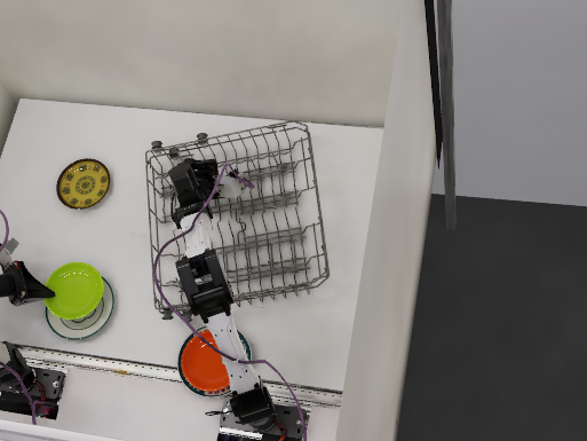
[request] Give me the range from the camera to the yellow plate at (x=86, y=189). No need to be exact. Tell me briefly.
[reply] 252 cm, roughly.
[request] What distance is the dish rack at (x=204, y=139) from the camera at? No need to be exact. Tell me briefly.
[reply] Its depth is about 241 cm.
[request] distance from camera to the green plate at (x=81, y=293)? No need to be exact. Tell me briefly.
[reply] 236 cm or so.
